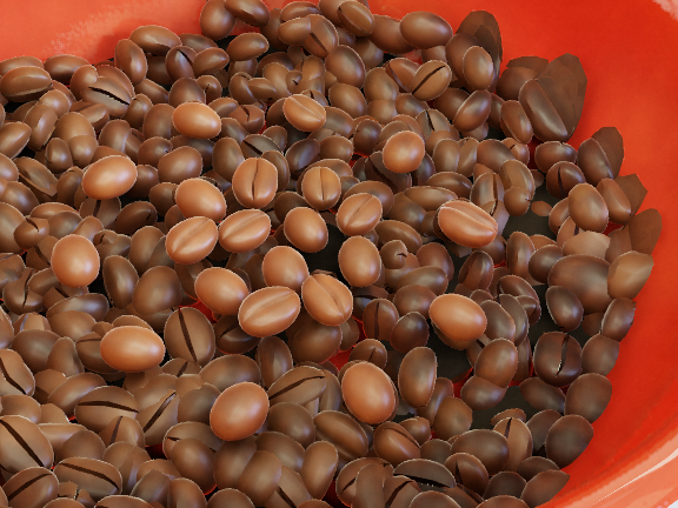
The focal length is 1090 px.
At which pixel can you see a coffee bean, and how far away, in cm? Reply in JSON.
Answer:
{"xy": [205, 118], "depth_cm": 20.0}

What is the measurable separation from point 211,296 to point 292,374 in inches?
0.71

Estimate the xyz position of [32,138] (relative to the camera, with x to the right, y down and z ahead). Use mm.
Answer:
(-56, -21, 199)

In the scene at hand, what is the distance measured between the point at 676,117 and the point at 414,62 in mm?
56

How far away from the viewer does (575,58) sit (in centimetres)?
20.1

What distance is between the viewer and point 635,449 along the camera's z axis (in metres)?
0.123

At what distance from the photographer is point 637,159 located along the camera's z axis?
0.628ft

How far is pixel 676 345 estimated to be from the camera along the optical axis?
0.526 feet

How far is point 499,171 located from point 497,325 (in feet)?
0.122

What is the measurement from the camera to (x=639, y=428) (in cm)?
14.7

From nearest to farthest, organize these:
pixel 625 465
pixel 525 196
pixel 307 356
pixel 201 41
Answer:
pixel 625 465 < pixel 307 356 < pixel 525 196 < pixel 201 41

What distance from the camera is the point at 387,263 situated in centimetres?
18.9

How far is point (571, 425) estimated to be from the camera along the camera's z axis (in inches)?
6.43

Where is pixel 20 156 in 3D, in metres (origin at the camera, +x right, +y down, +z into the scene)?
(-0.058, -0.018, 0.202)

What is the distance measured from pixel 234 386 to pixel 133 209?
4.5 centimetres

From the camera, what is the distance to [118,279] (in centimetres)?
18.0

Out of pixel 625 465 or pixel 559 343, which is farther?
pixel 559 343

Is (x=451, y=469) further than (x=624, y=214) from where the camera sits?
No
